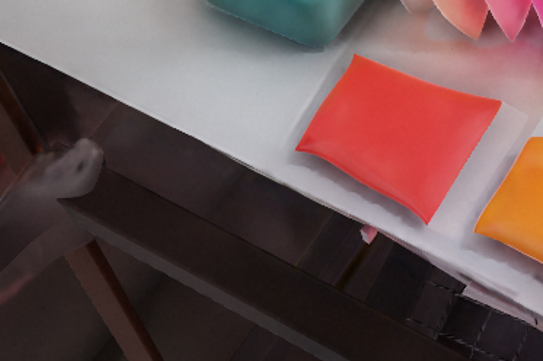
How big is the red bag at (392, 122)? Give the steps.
Actual size ≈ 7.1 cm
Edges: (333, 88), (490, 178)
Size in the image = √((490 − 333)² + (178 − 88)²) = 181 px
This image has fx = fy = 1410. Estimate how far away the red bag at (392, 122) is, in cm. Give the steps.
Depth = focal length × actual size ÷ size in the image = 1410 × 7.1 ÷ 181 = 55.3 cm
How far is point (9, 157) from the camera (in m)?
0.831
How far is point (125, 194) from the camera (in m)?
0.787
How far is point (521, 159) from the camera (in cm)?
52.1
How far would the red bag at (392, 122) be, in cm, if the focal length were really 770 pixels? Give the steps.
Depth = focal length × actual size ÷ size in the image = 770 × 7.1 ÷ 181 = 30.2 cm
